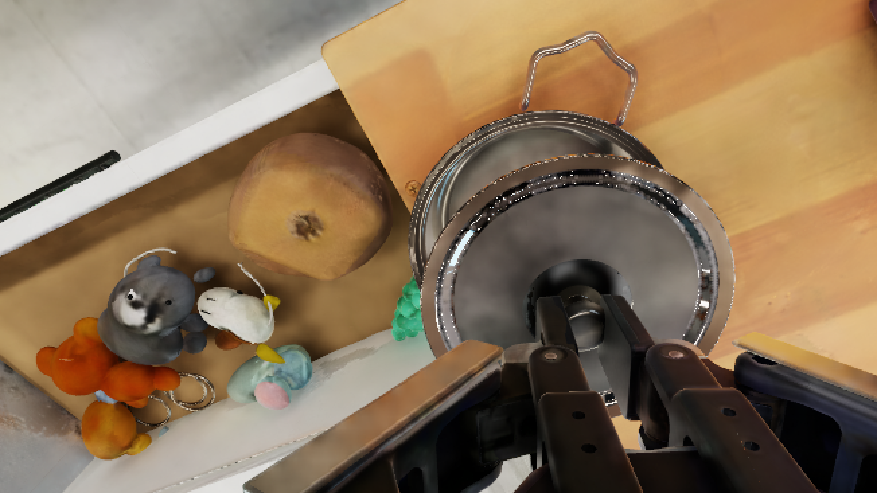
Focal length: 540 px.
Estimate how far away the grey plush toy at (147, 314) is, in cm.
32.3
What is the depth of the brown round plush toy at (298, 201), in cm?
25.0
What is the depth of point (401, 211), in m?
0.324
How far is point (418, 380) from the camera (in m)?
0.107
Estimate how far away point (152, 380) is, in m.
0.336
